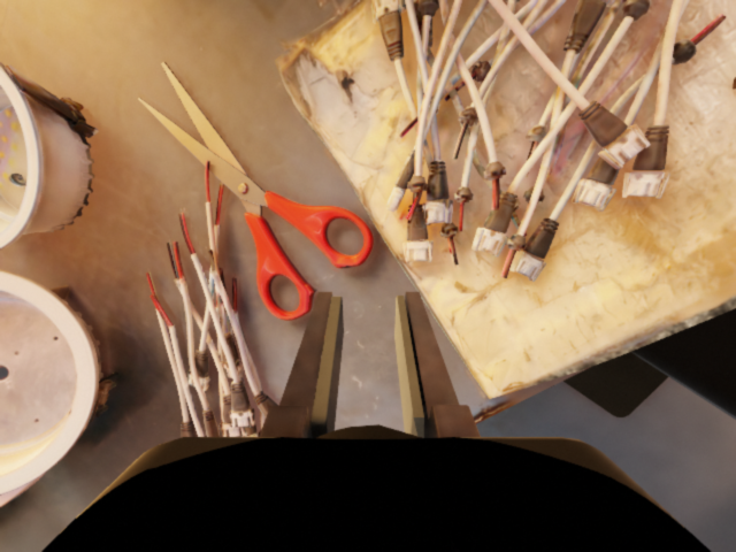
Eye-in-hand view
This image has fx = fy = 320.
Between the spot at pixel 612,158 and the red handled scissors at pixel 273,258, the lens is nearest to the spot at pixel 612,158.
Measured from the camera, the spot at pixel 18,175 is 9.1 inches away.
In camera coordinates, the wire at pixel 430,112 has a depth of 6.4 inches.
In camera coordinates, the spot at pixel 510,240 has a depth of 6.7 inches.
From where the picture was taken, the spot at pixel 648,346 is about 21.0 inches away.
Seen from the camera, the spot at pixel 359,93 lies at a depth of 7.3 inches.
Measured from the camera, the spot at pixel 658,194 is 6.1 inches away.
The spot at pixel 485,284 appears at a camera distance of 7.5 inches.
